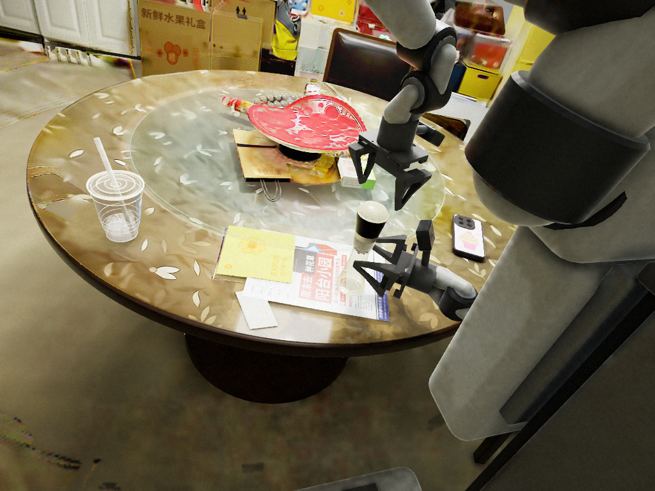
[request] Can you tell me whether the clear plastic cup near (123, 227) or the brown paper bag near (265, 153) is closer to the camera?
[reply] clear plastic cup
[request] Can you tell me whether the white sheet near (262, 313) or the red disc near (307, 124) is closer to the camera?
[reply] white sheet
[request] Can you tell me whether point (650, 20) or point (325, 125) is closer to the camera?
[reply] point (650, 20)
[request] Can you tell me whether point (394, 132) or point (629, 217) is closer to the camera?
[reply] point (629, 217)
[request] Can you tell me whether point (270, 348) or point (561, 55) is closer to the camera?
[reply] point (561, 55)
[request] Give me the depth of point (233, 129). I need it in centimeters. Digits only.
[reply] 124.8
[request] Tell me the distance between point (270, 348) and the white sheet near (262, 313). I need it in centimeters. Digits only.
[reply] 6.7
